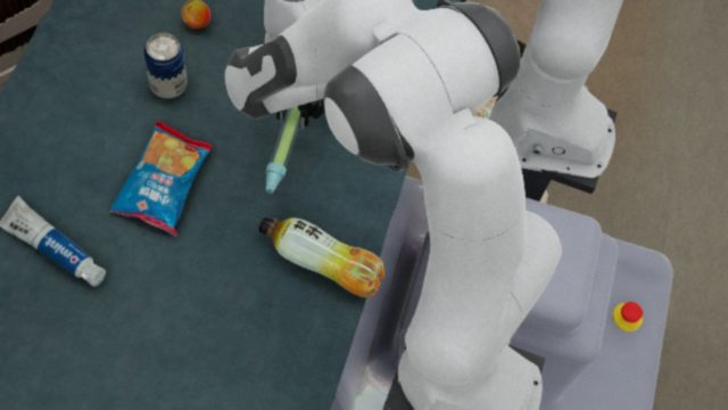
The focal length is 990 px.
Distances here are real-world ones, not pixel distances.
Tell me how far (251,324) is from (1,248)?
420mm

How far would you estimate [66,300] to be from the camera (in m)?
1.561

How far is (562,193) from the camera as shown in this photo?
255.7 centimetres

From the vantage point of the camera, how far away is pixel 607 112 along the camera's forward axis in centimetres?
179.7

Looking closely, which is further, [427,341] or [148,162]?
[148,162]

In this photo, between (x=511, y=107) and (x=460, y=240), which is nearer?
(x=460, y=240)

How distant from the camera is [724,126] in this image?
106.22 inches

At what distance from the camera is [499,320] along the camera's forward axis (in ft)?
3.830

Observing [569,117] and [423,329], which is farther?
[569,117]

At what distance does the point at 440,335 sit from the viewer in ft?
3.826

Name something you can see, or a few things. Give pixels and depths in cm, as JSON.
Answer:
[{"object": "long toy", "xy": [278, 158], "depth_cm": 163.0}, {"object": "fruit", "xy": [191, 11], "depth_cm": 178.3}, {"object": "drink bottle", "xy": [342, 260], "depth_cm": 156.4}]

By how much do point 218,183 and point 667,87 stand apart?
1544mm

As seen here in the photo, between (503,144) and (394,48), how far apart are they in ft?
0.486

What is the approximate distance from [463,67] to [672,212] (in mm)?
1707

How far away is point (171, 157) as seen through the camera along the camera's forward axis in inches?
65.16

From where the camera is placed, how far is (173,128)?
1722 mm

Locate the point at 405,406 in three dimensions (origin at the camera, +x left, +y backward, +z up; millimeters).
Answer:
(-63, -1512, -305)

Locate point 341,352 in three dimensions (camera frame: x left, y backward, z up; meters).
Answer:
(0.035, -1.562, -0.231)
